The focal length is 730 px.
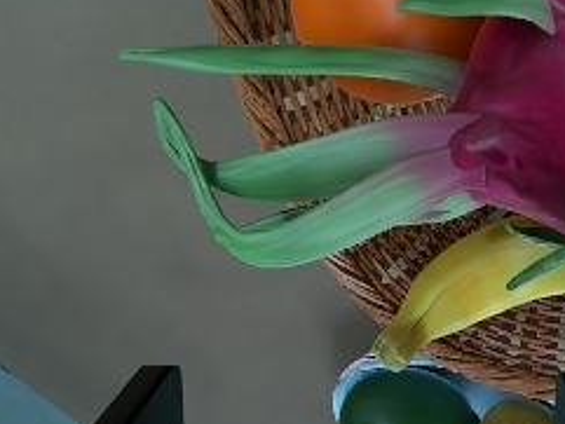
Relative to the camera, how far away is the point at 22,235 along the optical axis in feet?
1.868

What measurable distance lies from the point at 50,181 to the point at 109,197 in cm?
4.2

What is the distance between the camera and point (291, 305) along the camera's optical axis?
499 mm

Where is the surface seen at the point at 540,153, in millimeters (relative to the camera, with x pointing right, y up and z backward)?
(69, 16, -186)

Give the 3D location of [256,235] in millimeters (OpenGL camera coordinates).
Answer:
(-6, -6, -208)

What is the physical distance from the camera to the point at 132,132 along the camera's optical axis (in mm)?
436

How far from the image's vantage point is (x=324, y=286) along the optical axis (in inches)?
18.46

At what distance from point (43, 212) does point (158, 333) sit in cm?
13.2

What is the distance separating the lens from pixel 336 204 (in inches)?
8.08

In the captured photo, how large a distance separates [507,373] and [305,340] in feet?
0.637

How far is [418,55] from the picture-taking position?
0.710 feet

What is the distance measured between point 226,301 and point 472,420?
0.188 m

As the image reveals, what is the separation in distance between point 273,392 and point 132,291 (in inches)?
5.32

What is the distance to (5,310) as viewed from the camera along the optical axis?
26.40 inches

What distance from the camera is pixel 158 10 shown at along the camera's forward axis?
36.3 cm

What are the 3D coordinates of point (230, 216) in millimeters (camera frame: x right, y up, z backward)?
(-29, -2, -456)

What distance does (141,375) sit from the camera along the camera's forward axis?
0.152 metres
